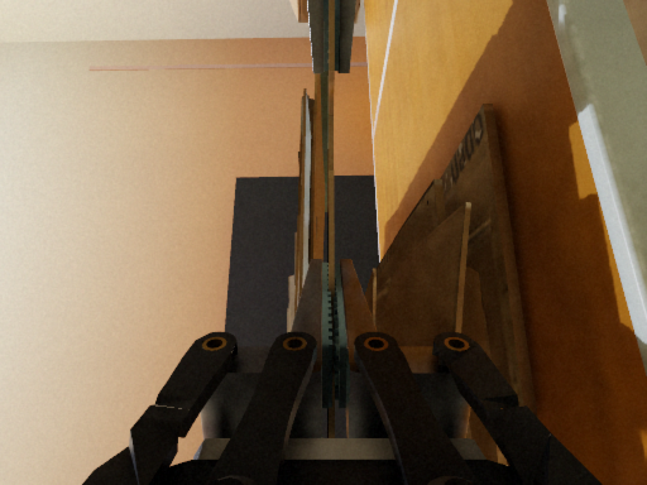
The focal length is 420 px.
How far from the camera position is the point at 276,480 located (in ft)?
0.228

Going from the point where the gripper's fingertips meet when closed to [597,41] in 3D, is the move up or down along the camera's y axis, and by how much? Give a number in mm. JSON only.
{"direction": "up", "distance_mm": 96}

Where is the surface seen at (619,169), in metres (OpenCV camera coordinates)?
(0.099, -0.024, 0.142)

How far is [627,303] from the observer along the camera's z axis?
133 mm

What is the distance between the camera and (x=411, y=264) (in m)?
0.331

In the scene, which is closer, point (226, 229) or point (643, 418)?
point (643, 418)

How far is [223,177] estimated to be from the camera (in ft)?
6.598

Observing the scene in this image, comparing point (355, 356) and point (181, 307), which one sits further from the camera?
point (181, 307)

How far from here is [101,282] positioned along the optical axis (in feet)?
5.986

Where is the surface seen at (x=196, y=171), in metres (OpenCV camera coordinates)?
(-0.609, -0.343, 2.026)

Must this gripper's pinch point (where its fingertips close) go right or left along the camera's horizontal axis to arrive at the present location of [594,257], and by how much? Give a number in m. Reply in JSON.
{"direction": "right", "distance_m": 0.094}

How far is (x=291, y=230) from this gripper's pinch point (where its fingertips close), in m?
1.424

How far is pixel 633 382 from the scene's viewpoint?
5.19 inches

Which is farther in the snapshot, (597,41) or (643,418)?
(597,41)

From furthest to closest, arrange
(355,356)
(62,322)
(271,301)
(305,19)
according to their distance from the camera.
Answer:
1. (62,322)
2. (271,301)
3. (305,19)
4. (355,356)

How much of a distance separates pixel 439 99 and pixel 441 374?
30.4 cm

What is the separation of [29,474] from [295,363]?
6.528 feet

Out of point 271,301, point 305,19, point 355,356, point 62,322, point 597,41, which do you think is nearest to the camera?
point 355,356

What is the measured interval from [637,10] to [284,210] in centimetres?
119.0

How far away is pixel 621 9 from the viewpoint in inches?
6.60

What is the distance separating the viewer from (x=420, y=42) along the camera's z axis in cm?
42.5

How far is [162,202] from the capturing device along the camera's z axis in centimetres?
196.5

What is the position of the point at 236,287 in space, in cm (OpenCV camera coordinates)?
(-31.0, 16.1, 151.3)

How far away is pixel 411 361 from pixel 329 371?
25 mm

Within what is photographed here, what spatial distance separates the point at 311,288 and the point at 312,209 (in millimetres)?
84

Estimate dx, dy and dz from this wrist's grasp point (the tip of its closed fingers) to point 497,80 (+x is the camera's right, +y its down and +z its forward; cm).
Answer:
(9.4, -10.9, 6.1)

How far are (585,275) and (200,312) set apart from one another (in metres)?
1.751
